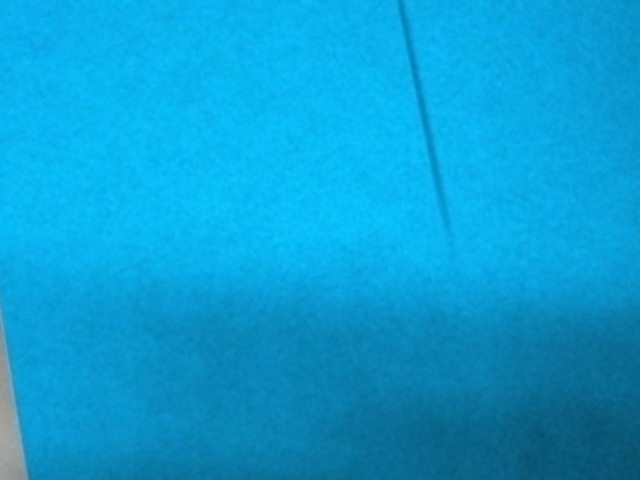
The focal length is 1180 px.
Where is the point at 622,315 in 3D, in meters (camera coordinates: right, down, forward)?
(0.048, 0.012, 0.188)

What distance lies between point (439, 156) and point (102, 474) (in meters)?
0.071

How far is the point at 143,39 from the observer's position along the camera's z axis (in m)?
0.179

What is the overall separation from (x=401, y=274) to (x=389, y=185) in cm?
1.4

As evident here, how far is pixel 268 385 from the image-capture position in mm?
176

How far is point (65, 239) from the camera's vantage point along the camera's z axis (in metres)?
0.173

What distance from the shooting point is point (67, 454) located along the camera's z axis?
0.169 metres

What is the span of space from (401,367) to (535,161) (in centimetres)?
4.0

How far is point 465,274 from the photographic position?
0.184 metres

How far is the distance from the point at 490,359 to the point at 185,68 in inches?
2.54

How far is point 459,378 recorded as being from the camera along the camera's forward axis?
181 millimetres

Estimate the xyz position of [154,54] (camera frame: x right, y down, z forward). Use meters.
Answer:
(-0.025, -0.028, 0.179)

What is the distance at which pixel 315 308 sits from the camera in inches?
7.04

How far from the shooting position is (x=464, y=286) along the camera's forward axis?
0.184 meters

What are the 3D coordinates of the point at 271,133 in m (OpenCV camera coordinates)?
(-0.007, -0.016, 0.181)

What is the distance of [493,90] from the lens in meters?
0.191
